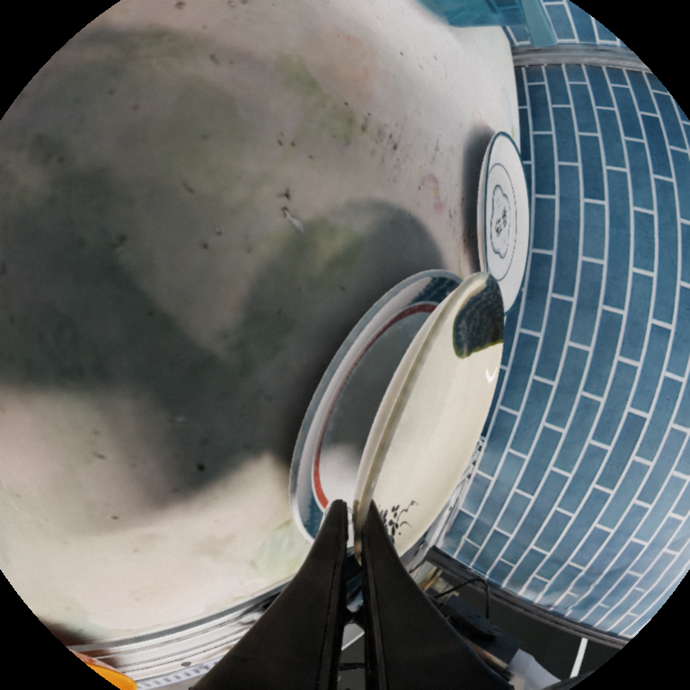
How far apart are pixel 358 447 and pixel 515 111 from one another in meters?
0.46

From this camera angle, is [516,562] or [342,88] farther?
[516,562]

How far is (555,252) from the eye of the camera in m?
0.32

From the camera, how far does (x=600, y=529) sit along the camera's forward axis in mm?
245

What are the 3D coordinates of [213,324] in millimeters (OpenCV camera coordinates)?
(-42, -6, 83)

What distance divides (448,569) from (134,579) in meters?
0.59

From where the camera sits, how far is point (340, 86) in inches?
3.35

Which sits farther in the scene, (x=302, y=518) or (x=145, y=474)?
(x=302, y=518)

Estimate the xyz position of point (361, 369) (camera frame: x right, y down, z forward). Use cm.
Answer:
(0.8, 1.1, 12.9)

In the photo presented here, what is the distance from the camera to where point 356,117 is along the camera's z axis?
0.10 m

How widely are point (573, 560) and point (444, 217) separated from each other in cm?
56.1

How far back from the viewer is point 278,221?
0.09 metres

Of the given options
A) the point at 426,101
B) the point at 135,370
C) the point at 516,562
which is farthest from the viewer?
the point at 516,562

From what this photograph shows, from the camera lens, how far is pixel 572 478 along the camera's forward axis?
0.30 metres

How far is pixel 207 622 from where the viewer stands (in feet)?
0.35

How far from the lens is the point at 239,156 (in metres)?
0.07

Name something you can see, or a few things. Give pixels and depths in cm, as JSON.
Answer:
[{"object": "cream plate", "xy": [464, 367], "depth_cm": 15.7}, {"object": "white plate", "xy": [500, 240], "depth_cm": 23.5}]

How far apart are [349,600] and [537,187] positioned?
56.5 centimetres
